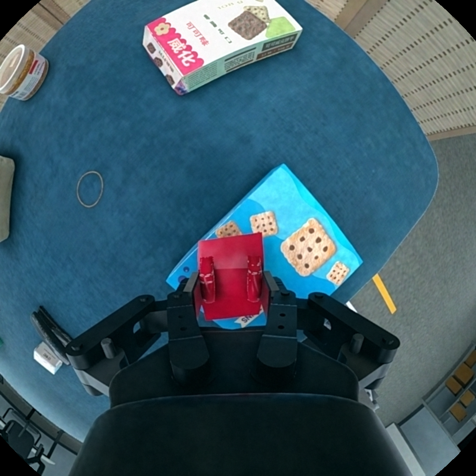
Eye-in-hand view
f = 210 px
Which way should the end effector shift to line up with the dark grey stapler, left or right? left
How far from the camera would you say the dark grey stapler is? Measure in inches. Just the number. 9.1
